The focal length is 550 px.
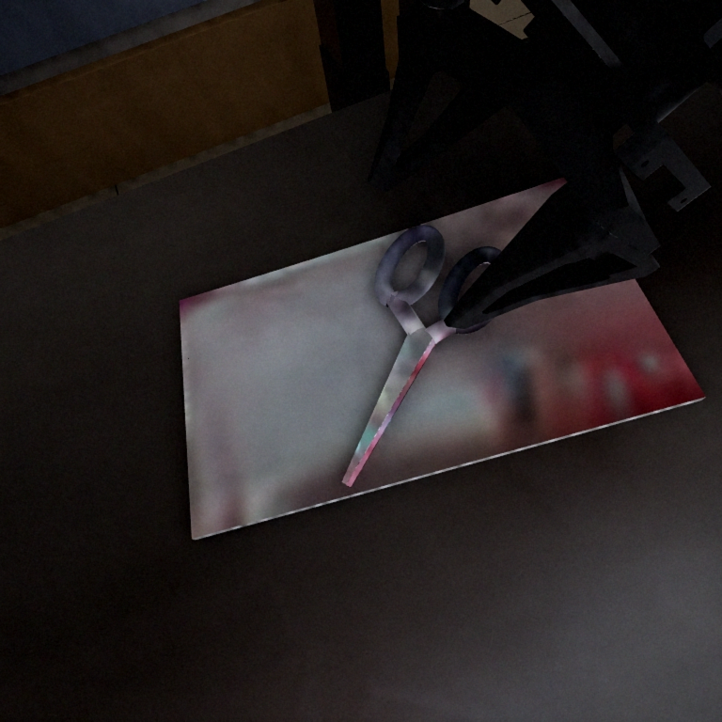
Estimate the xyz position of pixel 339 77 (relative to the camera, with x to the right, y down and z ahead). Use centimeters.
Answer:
(-2.2, -30.0, 58.0)

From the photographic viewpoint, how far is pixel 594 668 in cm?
19.9

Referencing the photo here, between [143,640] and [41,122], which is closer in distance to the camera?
[143,640]

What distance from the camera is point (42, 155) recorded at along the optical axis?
1242mm

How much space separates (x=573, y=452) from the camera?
0.232 meters

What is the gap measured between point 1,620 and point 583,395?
0.264 metres

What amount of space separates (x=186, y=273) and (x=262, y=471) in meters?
0.122

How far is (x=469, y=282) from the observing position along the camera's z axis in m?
0.270

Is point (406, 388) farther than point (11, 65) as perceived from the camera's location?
No

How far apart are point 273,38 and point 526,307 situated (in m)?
1.216

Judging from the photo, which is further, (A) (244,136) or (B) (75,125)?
(A) (244,136)

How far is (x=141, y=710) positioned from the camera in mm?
209

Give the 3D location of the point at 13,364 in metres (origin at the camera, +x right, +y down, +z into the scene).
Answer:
(-0.179, 0.002, 0.282)

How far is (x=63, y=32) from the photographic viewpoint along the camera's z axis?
104.6 centimetres

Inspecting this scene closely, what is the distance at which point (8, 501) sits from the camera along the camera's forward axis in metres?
0.251

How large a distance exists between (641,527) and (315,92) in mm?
1394

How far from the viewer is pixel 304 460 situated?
0.238m
